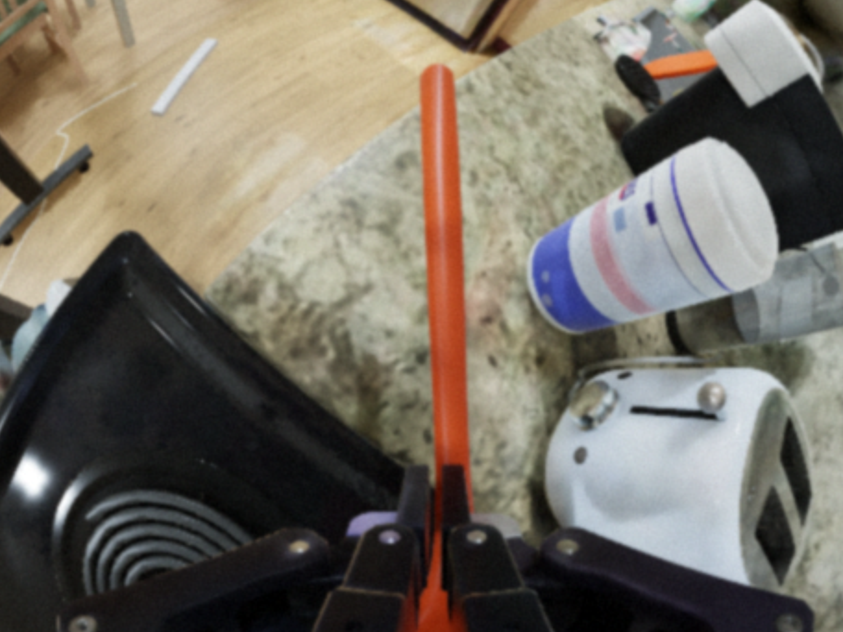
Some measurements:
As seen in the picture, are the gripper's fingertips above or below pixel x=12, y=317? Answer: below
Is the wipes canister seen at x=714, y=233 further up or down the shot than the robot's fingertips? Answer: up
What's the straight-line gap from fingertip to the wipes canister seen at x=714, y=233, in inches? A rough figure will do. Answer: 8 in
